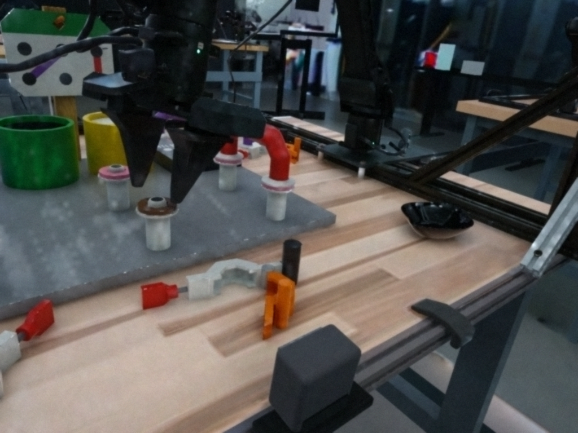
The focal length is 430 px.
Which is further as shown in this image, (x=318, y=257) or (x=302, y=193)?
(x=302, y=193)

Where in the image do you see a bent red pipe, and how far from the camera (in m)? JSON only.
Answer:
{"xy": [277, 154], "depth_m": 0.486}

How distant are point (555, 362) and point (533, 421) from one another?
36.2 centimetres

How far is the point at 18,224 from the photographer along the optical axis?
1.474ft

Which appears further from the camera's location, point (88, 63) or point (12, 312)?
point (88, 63)

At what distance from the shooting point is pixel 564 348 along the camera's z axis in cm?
167.0

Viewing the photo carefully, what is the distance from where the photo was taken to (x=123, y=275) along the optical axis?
38.7 cm

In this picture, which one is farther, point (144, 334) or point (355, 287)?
point (355, 287)

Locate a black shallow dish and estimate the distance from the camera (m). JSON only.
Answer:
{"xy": [439, 226], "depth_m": 0.582}

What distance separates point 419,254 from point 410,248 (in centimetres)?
1.5

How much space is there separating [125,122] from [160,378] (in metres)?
0.232

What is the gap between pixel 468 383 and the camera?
808mm

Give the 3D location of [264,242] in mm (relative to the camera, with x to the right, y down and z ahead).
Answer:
(-28, 30, 486)

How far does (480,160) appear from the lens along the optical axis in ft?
6.829

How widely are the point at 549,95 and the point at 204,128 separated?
0.428 metres

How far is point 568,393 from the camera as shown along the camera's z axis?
1.451 metres

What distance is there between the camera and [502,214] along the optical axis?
0.601 metres

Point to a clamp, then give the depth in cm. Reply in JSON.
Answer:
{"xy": [227, 270], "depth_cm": 41.0}

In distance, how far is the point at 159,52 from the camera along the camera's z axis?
0.357m

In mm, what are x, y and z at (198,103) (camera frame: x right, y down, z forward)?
(-71, -89, 340)
